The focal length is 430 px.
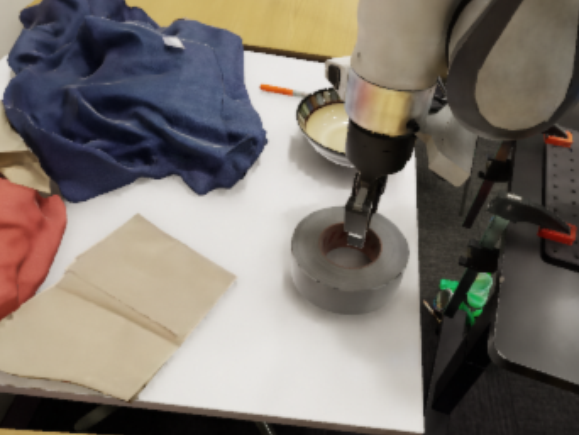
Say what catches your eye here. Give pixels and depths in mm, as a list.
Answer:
- folded brown napkin (109, 312): 514 mm
- navy blue sweater (134, 77): 796 mm

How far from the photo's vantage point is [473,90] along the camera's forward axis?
305 millimetres

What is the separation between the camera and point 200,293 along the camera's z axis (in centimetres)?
53.4

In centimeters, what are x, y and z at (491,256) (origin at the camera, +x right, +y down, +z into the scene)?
(28.3, 5.8, 55.0)

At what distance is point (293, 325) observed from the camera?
0.509 metres

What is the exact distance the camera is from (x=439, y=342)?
114.8 cm

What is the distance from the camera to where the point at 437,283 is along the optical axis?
1.409 meters

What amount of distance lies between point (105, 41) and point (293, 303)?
56.7 centimetres

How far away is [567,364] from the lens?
37.9cm

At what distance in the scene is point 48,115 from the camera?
0.775m

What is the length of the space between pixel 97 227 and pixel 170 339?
0.691 feet

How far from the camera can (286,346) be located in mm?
490

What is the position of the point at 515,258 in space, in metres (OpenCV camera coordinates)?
(0.277, 0.053, 0.478)
